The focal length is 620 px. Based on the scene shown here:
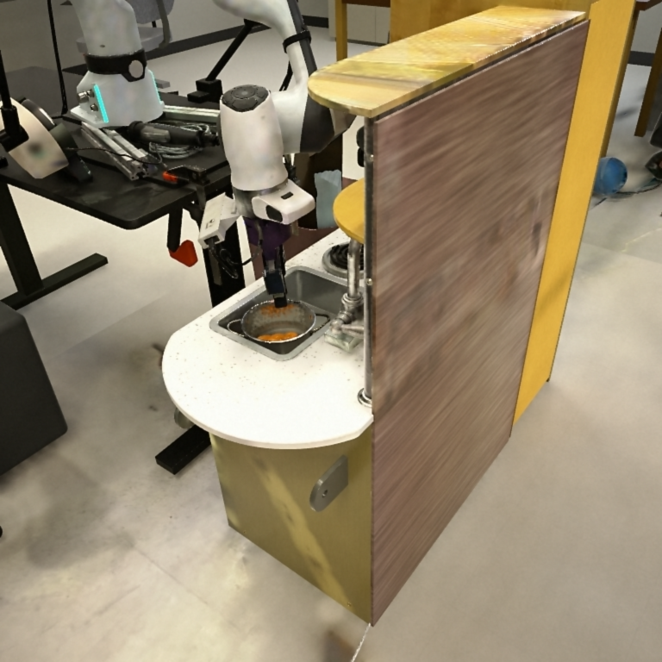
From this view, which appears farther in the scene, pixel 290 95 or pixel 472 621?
pixel 472 621

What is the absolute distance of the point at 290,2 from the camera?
942mm

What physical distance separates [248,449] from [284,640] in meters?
0.378

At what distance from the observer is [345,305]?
982mm

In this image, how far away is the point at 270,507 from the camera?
1.230 m

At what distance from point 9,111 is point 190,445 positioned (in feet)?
2.842

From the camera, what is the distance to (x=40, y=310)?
2157 mm

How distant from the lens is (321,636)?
1.198 m

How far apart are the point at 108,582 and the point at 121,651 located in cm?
16.0

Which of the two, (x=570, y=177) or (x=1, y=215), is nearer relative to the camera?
(x=570, y=177)

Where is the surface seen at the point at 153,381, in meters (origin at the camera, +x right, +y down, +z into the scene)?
(-0.521, 0.148, 1.830)

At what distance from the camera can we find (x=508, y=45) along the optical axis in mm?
844

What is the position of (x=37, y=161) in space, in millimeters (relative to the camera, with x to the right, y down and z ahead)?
(-547, -315, 1159)

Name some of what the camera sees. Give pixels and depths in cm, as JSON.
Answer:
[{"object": "tap spout", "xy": [353, 254], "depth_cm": 93.4}]

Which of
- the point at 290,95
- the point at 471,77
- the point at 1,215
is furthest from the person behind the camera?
the point at 1,215

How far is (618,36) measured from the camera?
1197 millimetres

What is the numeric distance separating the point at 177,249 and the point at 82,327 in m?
0.914

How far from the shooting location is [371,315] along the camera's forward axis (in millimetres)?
806
